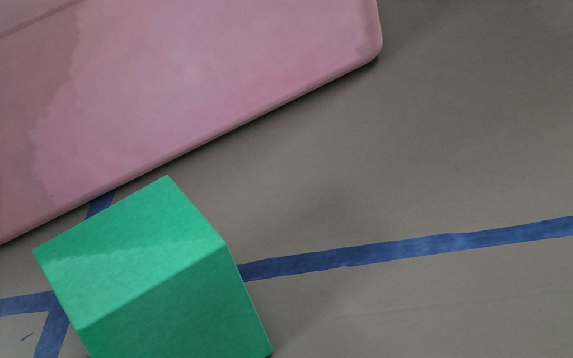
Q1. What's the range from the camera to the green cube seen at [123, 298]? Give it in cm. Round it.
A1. about 30 centimetres

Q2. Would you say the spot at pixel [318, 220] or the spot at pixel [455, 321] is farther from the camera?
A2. the spot at pixel [318, 220]

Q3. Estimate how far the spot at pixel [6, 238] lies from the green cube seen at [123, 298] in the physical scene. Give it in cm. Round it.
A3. about 14 centimetres

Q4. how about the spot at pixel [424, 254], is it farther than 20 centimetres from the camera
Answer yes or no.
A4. yes

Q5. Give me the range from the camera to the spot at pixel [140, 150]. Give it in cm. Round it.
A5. about 42 centimetres

